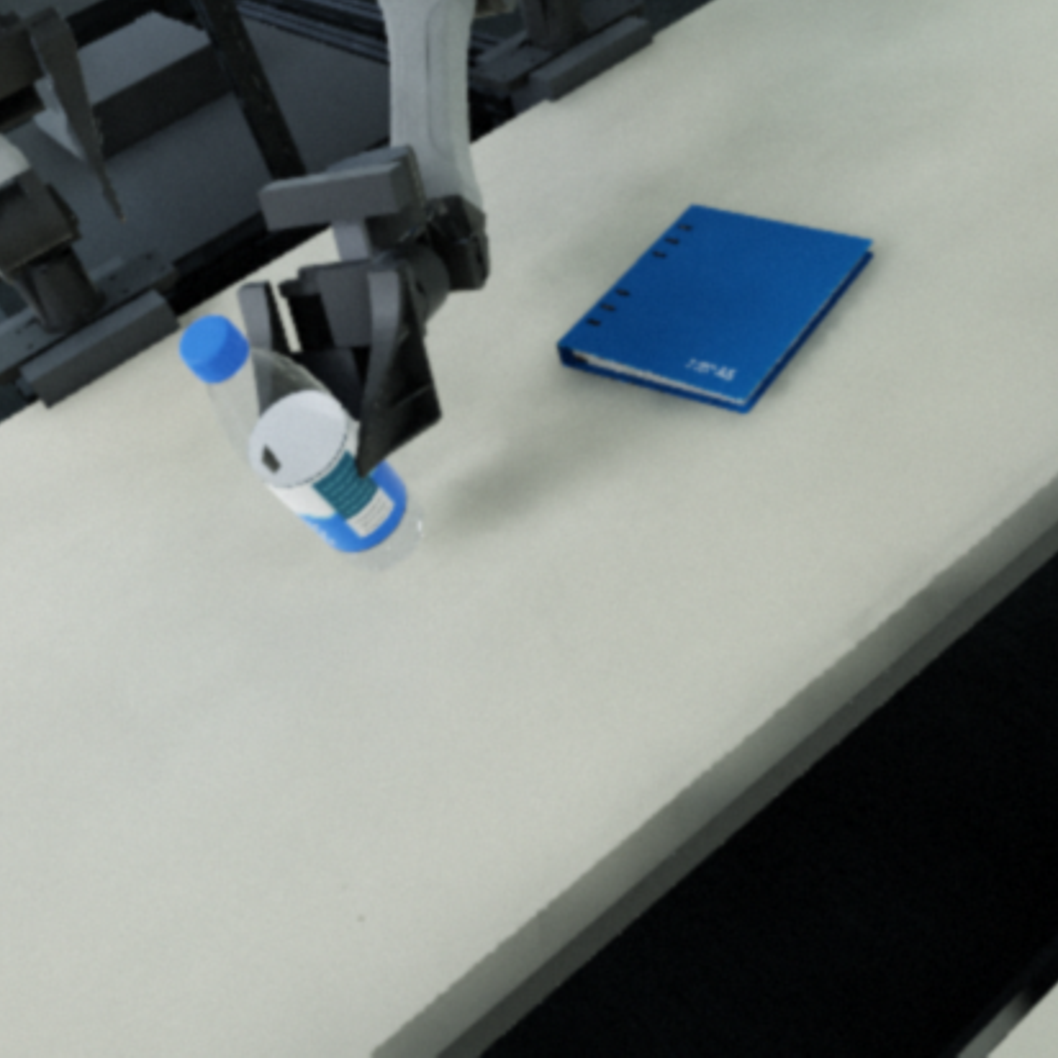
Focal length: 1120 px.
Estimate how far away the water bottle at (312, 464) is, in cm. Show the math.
Real span ≈ 5.9 cm
Edge pixels: (279, 498), (354, 423)
Span in the image = √((354 - 279)² + (498 - 423)²) = 106 px
Depth = focal length · real span / span in the image = 1120 · 5.9 / 106 = 62.3 cm
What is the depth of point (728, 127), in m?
1.02
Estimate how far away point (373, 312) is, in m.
0.66
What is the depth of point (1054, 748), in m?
1.28
